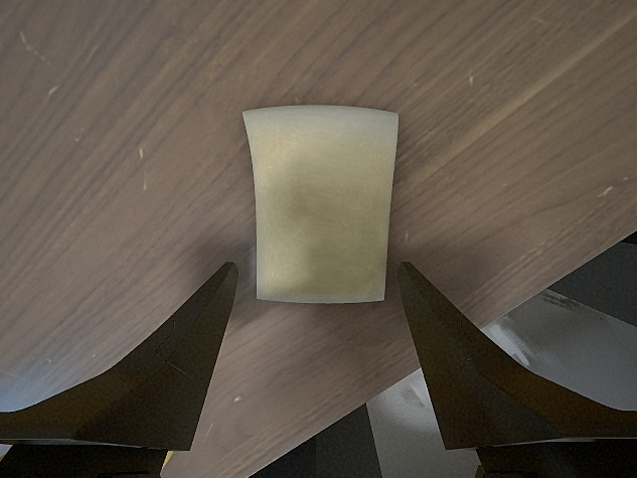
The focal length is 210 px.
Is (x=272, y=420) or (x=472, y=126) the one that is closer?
(x=472, y=126)

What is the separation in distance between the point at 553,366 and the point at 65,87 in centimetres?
194.4

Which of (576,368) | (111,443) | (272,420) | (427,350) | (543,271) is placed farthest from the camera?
(576,368)

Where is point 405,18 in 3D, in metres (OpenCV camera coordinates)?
(0.044, -0.112, 0.108)

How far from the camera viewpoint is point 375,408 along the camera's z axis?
124.9 cm

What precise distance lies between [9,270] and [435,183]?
27.5cm

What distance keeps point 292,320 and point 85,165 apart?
0.15 meters

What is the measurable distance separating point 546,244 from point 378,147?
12.6cm

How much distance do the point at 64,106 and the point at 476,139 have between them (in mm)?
229

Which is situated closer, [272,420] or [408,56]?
[408,56]

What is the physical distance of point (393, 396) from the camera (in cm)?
123.1

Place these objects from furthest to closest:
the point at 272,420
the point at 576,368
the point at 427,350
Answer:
the point at 576,368 → the point at 272,420 → the point at 427,350

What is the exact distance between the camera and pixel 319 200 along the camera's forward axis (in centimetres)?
10.9

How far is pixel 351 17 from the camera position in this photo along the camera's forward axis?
10.8 centimetres

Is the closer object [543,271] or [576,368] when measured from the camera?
[543,271]

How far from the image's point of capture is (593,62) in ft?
0.37

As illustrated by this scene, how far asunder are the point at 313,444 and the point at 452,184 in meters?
0.30

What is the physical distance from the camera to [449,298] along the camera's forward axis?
14.2 cm

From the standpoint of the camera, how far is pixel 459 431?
0.08 metres

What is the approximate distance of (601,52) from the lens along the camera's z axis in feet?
0.36

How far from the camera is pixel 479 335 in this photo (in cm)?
7.6

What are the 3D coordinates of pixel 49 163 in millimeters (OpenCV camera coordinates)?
(-156, -44, 124)

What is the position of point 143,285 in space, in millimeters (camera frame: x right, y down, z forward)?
(-115, 30, 141)
